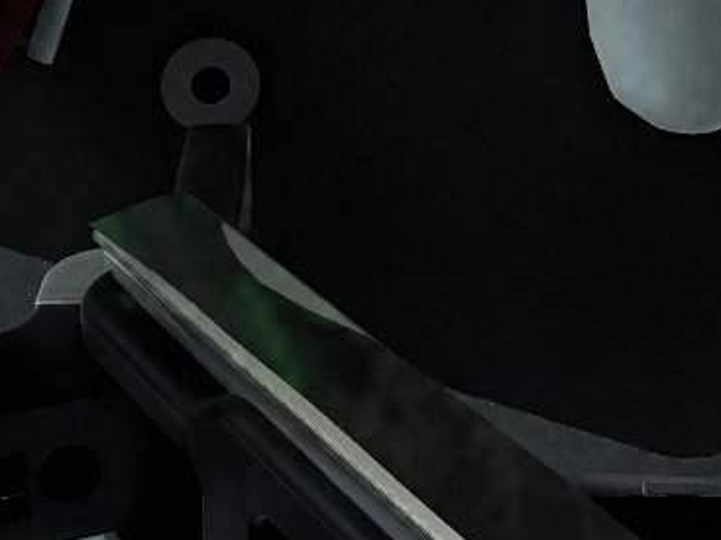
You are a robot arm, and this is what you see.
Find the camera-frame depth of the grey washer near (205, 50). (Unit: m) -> Approximately 0.277 meters.
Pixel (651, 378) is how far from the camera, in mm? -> 300 millimeters from the camera.
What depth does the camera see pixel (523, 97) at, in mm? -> Depth: 286 millimeters.
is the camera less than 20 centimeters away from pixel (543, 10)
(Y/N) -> N
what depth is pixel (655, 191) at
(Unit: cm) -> 29.2 centimeters or so.
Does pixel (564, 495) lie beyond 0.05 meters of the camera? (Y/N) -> Y
